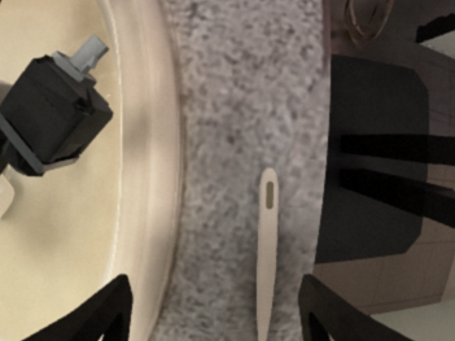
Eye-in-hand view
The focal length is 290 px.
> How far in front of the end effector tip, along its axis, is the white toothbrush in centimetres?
6.8 cm
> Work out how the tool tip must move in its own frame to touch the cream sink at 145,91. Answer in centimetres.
Left by 4.2 cm / up by 6.1 cm / forward by 10.2 cm
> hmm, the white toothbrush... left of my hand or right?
Right
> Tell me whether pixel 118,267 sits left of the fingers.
Yes
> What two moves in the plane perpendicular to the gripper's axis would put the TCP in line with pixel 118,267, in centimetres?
Left by 7.1 cm / down by 5.4 cm
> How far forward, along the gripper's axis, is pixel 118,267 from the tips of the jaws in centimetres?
7.0 cm
